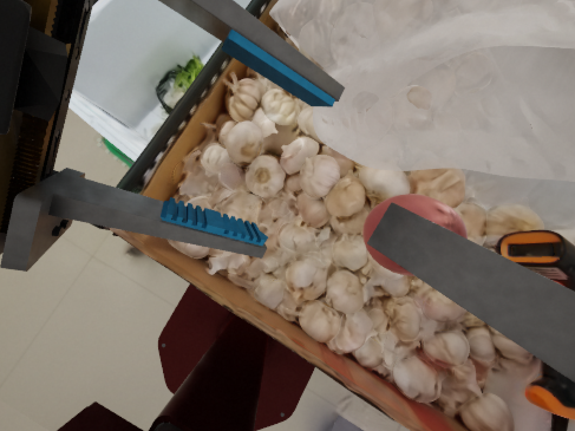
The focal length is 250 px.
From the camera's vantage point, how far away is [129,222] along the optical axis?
0.093 metres

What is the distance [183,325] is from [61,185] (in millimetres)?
891

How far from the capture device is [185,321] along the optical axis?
0.847m

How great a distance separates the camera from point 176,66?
850mm

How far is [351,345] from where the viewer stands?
0.959 ft

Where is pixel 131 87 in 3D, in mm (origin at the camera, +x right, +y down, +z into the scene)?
(-488, -402, 776)

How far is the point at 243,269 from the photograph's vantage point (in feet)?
1.136

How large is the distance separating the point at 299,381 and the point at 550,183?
84.4cm

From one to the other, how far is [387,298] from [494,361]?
0.167m

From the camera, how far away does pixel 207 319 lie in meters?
0.849

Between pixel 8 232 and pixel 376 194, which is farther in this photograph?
pixel 376 194

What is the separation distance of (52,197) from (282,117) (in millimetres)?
276

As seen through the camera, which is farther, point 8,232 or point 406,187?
point 406,187

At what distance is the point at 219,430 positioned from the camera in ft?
1.131

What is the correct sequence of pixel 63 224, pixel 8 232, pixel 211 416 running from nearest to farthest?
pixel 8 232 → pixel 63 224 → pixel 211 416

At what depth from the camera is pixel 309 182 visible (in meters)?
0.296

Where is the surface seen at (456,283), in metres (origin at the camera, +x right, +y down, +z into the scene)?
(0.063, 0.026, 0.092)
